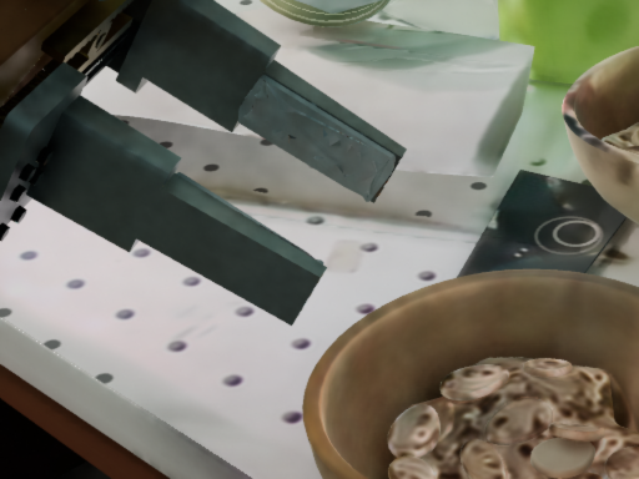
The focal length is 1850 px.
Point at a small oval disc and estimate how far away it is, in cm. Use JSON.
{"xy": [511, 430], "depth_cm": 45.1}
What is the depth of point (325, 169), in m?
0.458
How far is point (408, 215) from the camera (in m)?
0.593
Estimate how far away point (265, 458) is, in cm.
48.5
